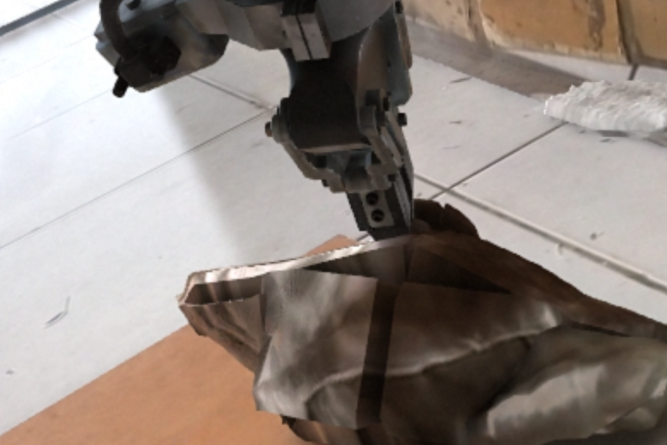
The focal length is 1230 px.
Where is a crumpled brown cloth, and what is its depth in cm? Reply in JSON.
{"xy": [454, 300], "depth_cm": 47.1}
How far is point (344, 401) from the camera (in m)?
0.471
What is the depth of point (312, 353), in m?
0.487
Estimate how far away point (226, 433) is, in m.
0.562
